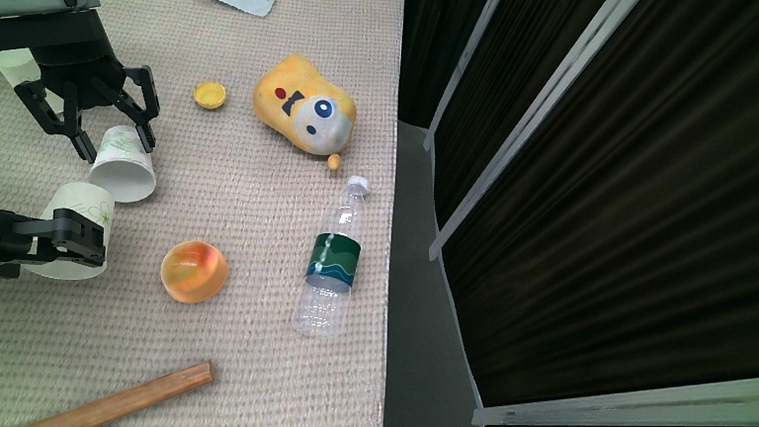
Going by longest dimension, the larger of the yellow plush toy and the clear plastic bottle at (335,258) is the clear plastic bottle.
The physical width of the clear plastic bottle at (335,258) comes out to 58 millimetres.
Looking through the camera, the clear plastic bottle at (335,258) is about 464 millimetres away.
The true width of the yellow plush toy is 101 millimetres.
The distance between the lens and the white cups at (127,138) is 498 millimetres.
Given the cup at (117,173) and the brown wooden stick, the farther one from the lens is the cup.
